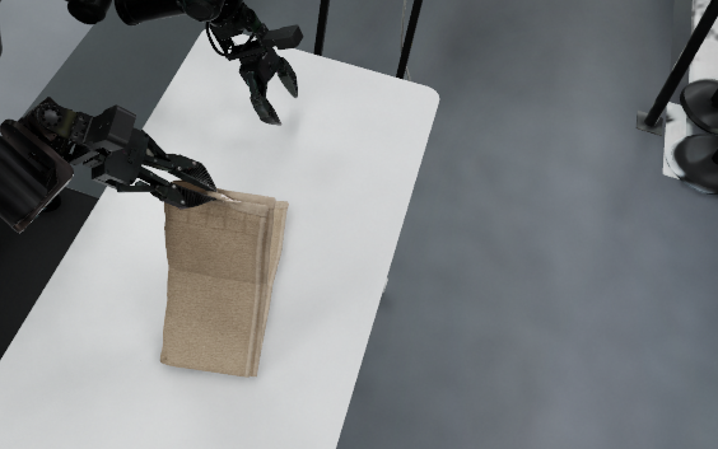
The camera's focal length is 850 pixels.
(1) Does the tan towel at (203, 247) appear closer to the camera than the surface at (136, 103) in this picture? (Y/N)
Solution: Y
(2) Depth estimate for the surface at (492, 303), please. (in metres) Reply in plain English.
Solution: From the viewpoint of this photo, the surface at (492, 303) is 2.65 metres away.
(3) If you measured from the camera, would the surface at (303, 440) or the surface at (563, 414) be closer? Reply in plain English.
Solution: The surface at (303, 440) and the surface at (563, 414) differ in depth, and the closer of them is the surface at (303, 440).
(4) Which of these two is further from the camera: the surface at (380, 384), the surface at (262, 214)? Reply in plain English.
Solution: Between the surface at (380, 384) and the surface at (262, 214), the one lying at greater depth is the surface at (380, 384).
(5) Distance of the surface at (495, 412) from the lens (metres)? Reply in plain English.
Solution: Seen from the camera, the surface at (495, 412) lies at a depth of 2.42 metres.
